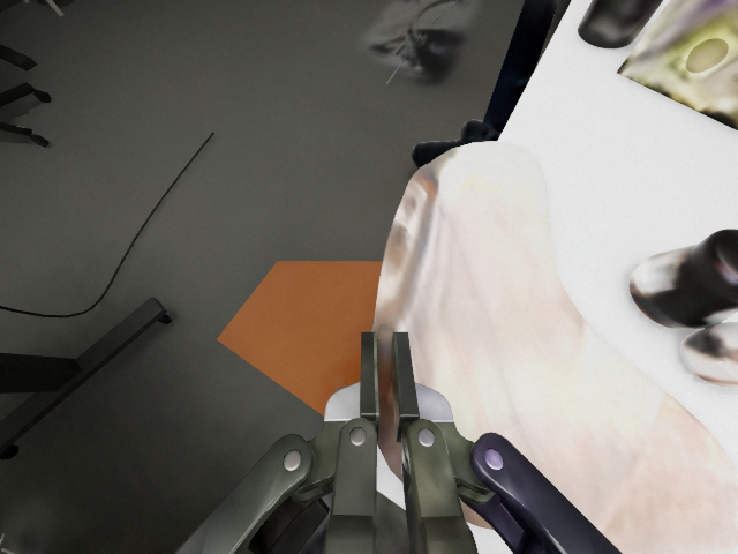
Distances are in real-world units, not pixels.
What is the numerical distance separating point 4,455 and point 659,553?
1373 millimetres

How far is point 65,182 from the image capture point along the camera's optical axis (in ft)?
3.88

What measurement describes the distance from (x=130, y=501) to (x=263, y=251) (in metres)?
0.81

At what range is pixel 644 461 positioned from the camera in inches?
7.04

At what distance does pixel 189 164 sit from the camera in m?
1.20

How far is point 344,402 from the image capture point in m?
0.10

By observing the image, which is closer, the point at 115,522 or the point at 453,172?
the point at 453,172

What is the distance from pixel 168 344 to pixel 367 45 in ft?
5.88

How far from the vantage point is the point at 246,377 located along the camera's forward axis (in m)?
0.83

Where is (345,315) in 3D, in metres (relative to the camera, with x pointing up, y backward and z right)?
(-0.130, -0.888, -0.080)

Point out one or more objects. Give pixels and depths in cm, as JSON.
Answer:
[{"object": "dark waisted cylinder", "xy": [682, 278], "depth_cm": 18.8}]

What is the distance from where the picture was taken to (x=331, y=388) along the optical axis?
31.61 inches

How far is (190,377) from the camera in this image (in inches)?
33.13

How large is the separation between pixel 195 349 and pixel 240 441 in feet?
1.09

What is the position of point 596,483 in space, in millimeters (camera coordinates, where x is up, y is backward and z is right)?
(-137, -175, 151)

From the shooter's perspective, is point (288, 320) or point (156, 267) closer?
point (288, 320)

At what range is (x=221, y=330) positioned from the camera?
2.942ft

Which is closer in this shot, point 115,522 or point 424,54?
point 115,522
